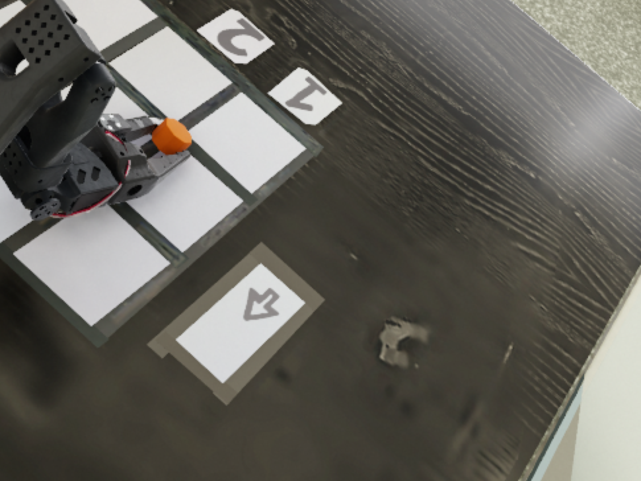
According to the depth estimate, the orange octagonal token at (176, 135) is 78.0 centimeters from the camera.
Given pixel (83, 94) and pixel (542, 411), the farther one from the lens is pixel (542, 411).
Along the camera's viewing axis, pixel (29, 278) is 70.5 centimeters out.
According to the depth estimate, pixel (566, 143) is 102.9 centimeters from the camera.
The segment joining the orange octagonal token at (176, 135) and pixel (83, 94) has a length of 20.9 centimeters.
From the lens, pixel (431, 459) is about 75.2 centimeters away.
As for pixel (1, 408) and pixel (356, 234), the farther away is pixel (356, 234).
